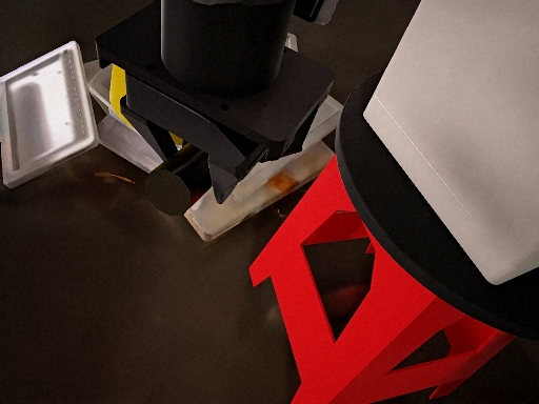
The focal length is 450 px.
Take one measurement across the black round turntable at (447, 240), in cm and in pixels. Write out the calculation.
Actual size ≈ 28.7 cm
Endpoints: (344, 106), (521, 337)
Apparent size = √((521 - 344)² + (337 - 106)²) = 291 px
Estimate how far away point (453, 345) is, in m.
0.833
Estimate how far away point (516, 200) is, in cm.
36.1
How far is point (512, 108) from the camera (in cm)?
34.6
